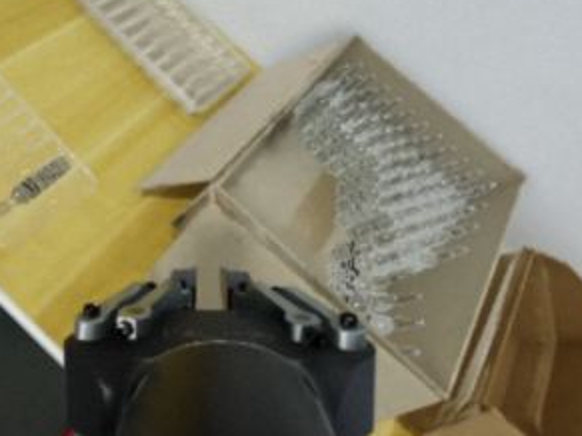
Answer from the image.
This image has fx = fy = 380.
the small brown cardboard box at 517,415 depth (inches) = 19
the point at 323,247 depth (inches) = 18
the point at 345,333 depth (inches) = 5
